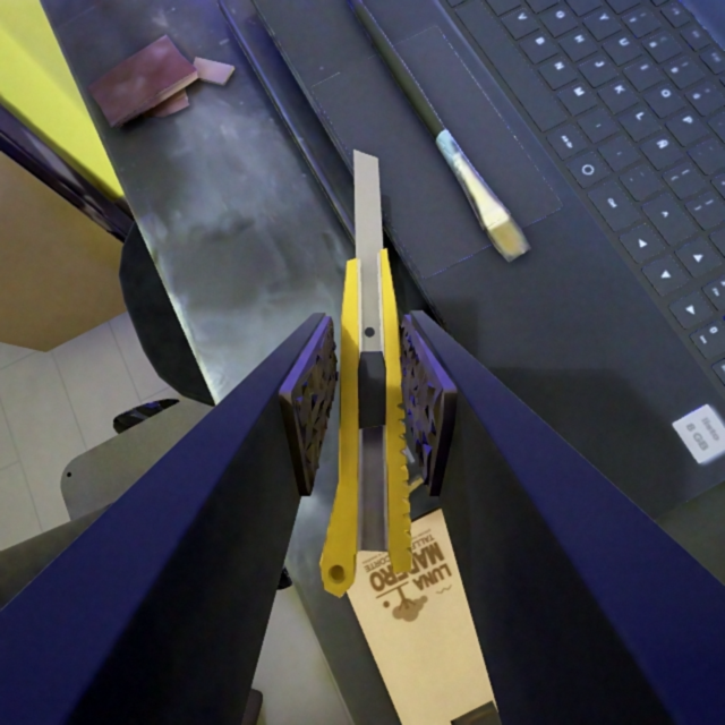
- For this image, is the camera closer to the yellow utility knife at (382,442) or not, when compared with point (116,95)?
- Yes.
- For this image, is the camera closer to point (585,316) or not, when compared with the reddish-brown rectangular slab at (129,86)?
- Yes.
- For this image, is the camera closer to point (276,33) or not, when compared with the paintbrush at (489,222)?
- No.
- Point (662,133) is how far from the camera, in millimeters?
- Around 119 millimeters.
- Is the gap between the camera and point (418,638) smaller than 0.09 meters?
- No.
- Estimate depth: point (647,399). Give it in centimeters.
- Around 10.5 centimeters.
